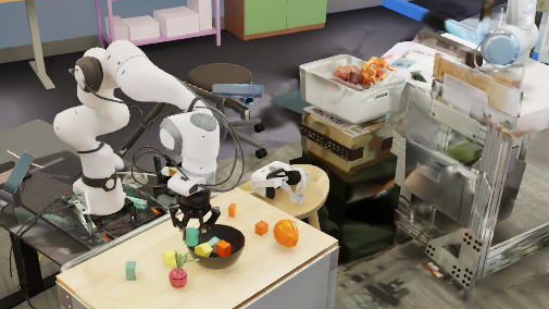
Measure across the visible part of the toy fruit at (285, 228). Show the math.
Actual span ~ 8.6 cm
Opposite edges: (285, 218), (285, 247)
Apparent span = 247 - 218 = 29 px
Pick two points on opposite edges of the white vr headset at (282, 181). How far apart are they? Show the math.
Actual span ~ 20.2 cm
Opposite edges: (252, 174), (304, 187)
Apparent span = sqrt((304 - 252)**2 + (187 - 174)**2) = 54 px
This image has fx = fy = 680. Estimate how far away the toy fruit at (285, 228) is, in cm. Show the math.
Distance = focal length * actual span / apparent span = 680 * 8.6 / 29 = 201.7 cm
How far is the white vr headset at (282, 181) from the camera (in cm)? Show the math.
Distance = focal length * actual span / apparent span = 680 * 20.2 / 54 = 254.4 cm
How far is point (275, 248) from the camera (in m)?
2.049
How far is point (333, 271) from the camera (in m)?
2.127
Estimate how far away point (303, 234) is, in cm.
211.3
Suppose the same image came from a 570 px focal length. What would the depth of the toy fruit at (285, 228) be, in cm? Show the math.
Distance = focal length * actual span / apparent span = 570 * 8.6 / 29 = 169.0 cm
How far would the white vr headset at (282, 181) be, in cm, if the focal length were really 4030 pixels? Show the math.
Distance = focal length * actual span / apparent span = 4030 * 20.2 / 54 = 1507.5 cm
